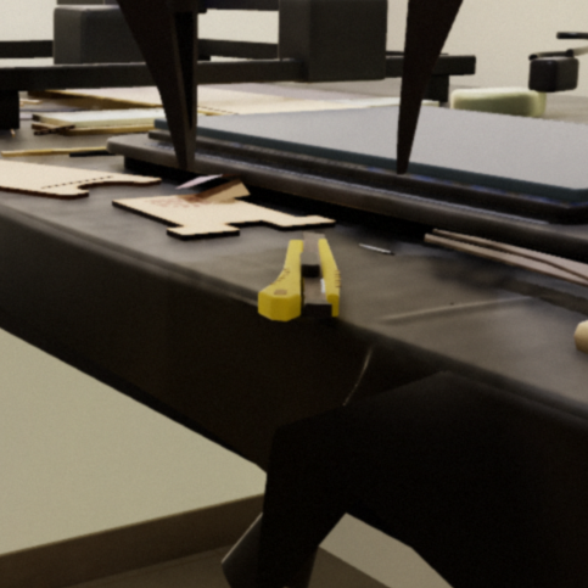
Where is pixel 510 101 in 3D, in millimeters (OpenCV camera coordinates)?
(197, -176, 1211)

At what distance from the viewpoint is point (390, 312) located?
0.484m

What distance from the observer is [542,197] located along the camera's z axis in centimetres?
58.4

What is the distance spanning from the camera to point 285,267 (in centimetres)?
51.3

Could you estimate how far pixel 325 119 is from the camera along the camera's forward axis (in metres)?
0.848

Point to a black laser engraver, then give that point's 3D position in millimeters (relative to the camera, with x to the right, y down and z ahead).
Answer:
(341, 50), at (44, -230, 1242)

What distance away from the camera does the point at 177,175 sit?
79.8 centimetres

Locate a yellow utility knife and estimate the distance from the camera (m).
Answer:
(302, 258), 0.522 m

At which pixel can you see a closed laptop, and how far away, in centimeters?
[539, 169], 62.1 centimeters

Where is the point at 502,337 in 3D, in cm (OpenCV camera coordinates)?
(7.1, 1.5, 45.0)

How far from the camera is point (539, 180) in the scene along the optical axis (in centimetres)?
58.5

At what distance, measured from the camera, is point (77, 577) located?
1.899 m

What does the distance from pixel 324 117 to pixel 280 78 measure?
0.364 m

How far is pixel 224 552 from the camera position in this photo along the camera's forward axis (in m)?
2.030

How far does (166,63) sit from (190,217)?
0.612 feet
